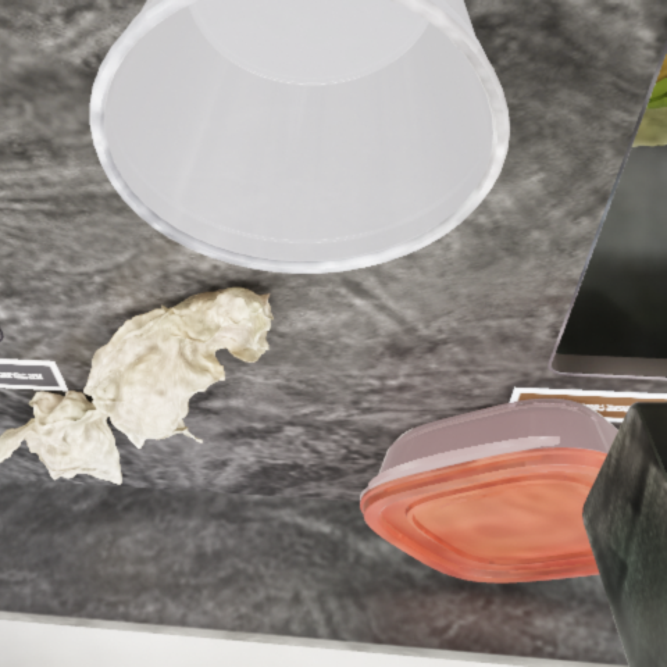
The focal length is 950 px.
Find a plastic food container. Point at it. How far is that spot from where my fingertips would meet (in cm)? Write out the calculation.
Where the fingertips would meet: at (243, 382), depth ≈ 11.2 cm
Plastic food container: at (448, 439), depth ≈ 52.8 cm
Ahead = object depth − fingertip depth = 52.8 − 11.2 = 41.6 cm
Right of the fingertips ≈ 12.3 cm
Down from the fingertips ≈ 5.3 cm
Distance = √(ahead² + right² + down²) = √(41.6² + 12.3² + 5.3²) = 43.7 cm
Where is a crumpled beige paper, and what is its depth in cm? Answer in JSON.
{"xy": [159, 374], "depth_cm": 46.4}
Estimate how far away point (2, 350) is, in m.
0.545
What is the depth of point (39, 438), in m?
0.581
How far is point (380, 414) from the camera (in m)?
0.559
